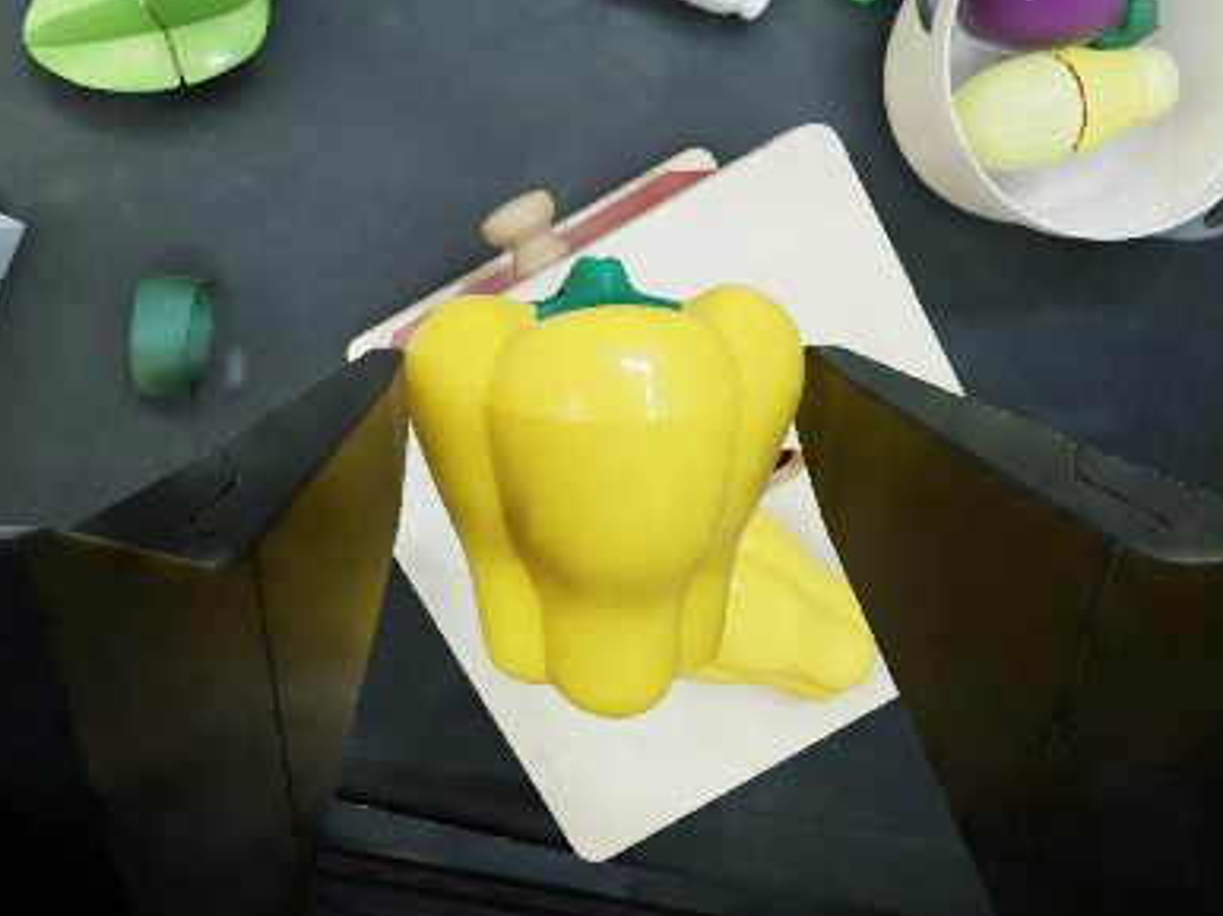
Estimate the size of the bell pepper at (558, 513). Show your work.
Real size ≈ 5.4 cm
Opposite edges: (506, 674), (632, 285)
Apparent size = √((632 - 506)² + (674 - 285)²) = 409 px
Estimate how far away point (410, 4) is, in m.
0.320
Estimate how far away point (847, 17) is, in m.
0.330
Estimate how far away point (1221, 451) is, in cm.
36.4
